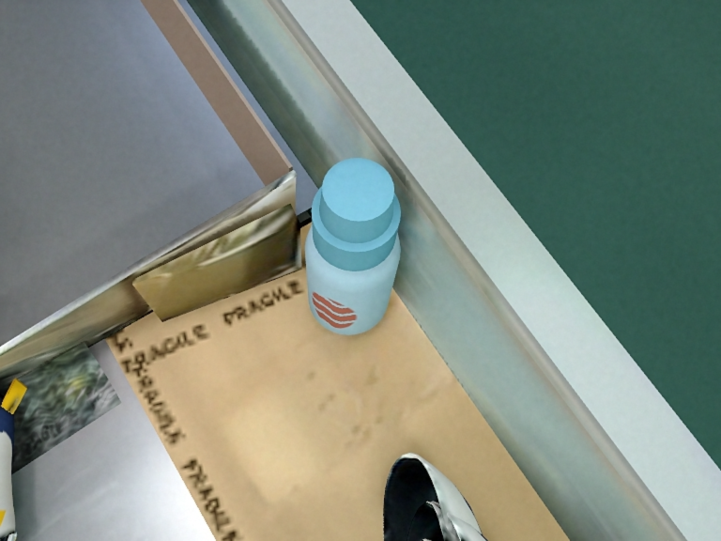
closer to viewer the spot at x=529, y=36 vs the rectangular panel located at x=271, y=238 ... The rectangular panel located at x=271, y=238
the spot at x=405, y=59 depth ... 29.4 inches
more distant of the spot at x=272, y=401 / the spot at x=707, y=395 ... The spot at x=707, y=395
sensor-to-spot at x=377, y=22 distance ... 30.0 inches
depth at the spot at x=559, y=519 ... 20.7 inches
